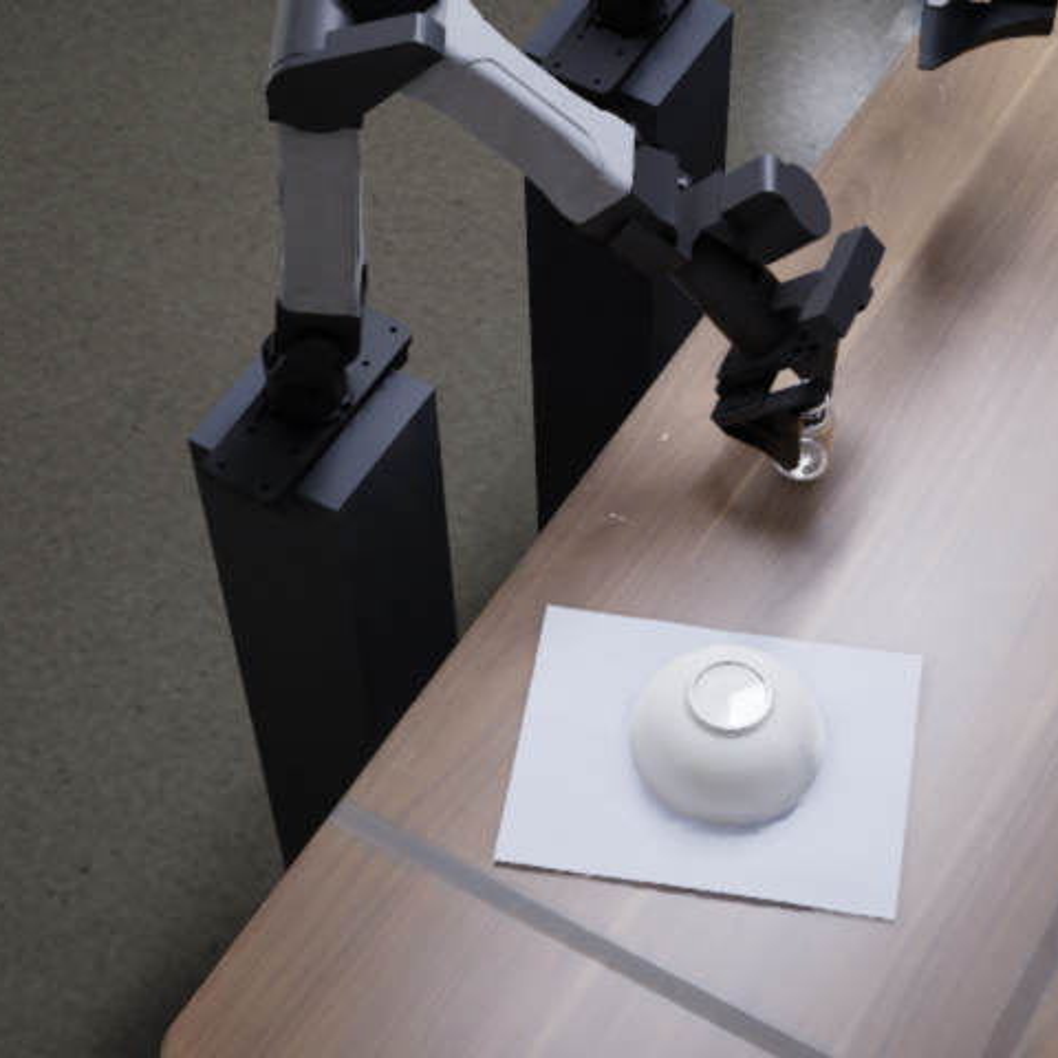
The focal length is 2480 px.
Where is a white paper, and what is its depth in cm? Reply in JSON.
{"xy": [818, 847], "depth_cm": 172.7}
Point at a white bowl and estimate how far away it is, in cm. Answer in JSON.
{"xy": [737, 730], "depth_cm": 170.9}
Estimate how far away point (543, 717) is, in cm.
178.6
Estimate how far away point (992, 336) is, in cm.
200.0
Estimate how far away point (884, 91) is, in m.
2.159
